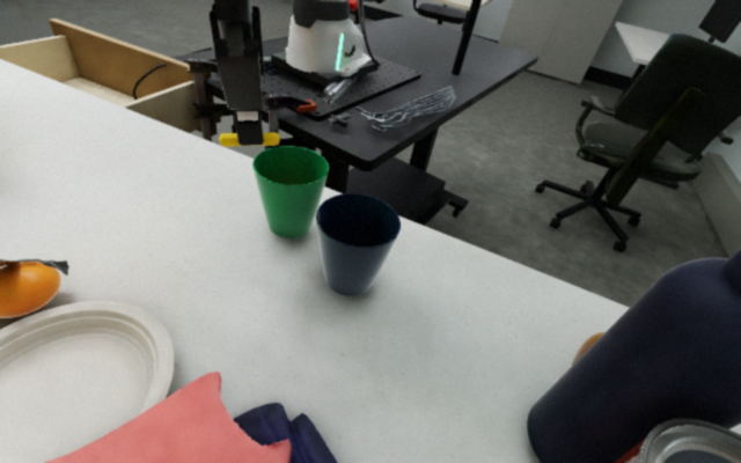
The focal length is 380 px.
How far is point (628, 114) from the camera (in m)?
1.601
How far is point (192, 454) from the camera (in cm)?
23.0
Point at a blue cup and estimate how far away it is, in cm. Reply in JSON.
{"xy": [364, 223], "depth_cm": 39.8}
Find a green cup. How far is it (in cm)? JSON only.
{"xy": [303, 173], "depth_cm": 44.3}
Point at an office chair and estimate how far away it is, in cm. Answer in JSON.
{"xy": [674, 80], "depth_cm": 142.3}
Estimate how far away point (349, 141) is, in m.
0.730
